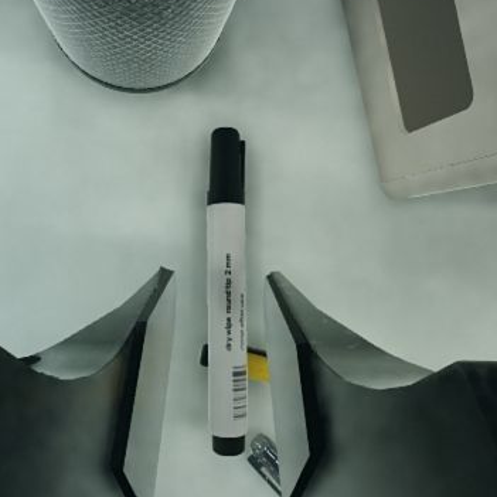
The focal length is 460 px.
nearest to gripper (the spot at (433, 136) | the white marker at (224, 276)): the white marker at (224, 276)
